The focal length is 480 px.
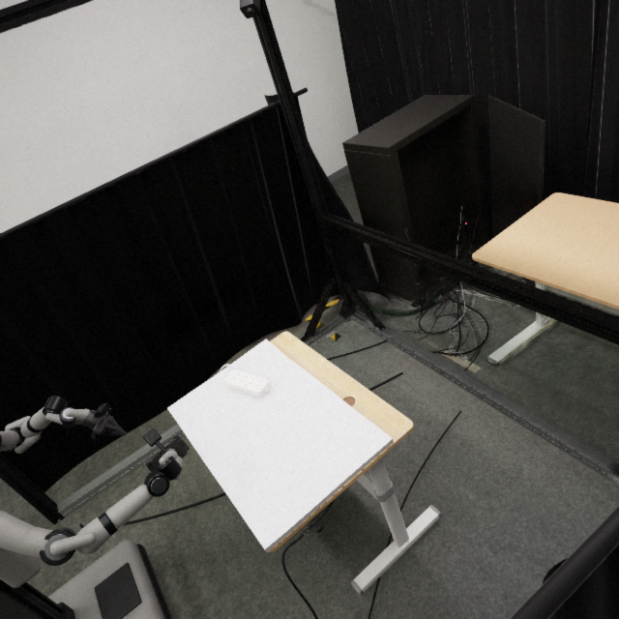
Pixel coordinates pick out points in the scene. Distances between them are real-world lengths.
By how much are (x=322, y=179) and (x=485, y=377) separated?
1446 mm

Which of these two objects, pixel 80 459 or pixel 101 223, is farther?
pixel 80 459

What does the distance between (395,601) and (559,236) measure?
5.098 ft

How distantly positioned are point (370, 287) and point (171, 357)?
135.7 centimetres

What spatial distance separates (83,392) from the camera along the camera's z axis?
257.6 centimetres

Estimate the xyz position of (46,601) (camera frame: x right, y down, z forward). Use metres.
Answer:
(-0.945, 1.050, 1.740)

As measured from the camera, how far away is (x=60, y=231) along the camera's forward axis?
2114mm

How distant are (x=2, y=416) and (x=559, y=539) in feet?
8.276

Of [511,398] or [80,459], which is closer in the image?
[511,398]

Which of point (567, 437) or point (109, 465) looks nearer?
point (567, 437)

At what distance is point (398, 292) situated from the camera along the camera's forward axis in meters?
3.029

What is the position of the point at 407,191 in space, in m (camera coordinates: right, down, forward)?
(0.566, -0.677, 2.786)

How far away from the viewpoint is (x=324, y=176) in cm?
274.8

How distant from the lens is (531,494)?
1.922 metres

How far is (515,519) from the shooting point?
1.865 metres

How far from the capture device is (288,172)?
8.677 ft

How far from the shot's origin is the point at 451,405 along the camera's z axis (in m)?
2.369
